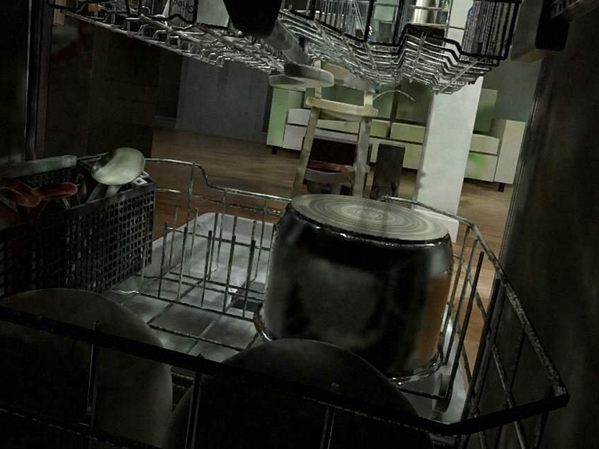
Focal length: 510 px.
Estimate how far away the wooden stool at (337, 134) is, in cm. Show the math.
Real size ~ 30.6 cm
Opposite edges: (306, 129), (369, 140)
Apparent size = sqrt((369 - 306)**2 + (140 - 129)**2) = 64 px
Distance = focal length * real size / apparent size = 510 * 30.6 / 64 = 243.8 cm
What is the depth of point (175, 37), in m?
0.747
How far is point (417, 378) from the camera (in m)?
0.552
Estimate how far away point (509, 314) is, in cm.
44.4
